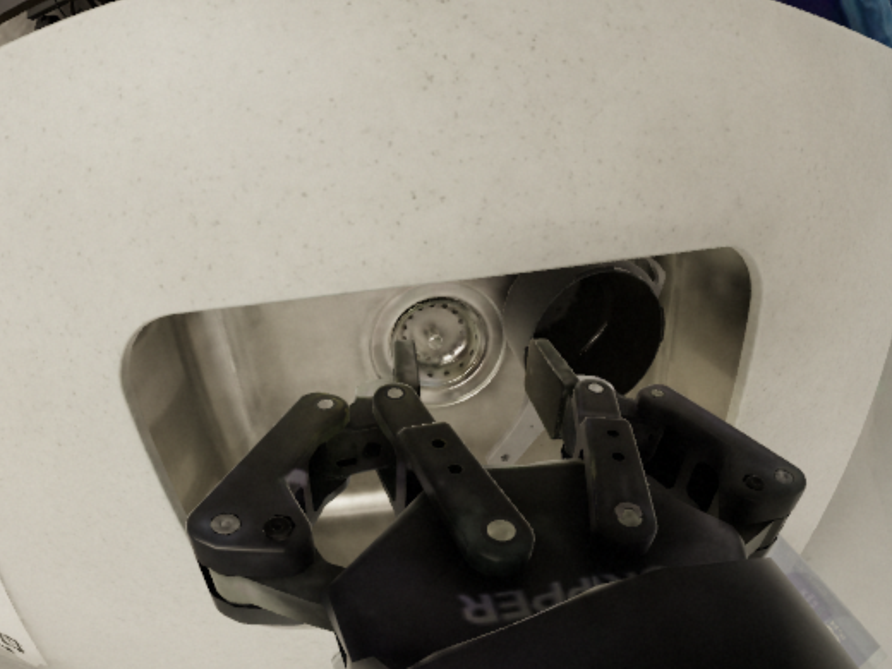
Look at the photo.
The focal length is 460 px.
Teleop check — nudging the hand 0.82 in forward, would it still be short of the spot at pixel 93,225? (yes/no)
yes
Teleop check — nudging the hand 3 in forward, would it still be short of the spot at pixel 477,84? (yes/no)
no
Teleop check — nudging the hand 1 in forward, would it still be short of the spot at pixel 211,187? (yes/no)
yes
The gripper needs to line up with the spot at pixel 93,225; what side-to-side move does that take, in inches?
6.7 to the left
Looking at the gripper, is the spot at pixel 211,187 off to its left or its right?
left
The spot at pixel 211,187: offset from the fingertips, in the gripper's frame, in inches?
4.2 to the left, 2.5 up, 1.5 forward
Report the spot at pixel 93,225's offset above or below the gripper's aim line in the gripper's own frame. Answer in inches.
2.0 up
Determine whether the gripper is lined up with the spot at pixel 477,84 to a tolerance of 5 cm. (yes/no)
no
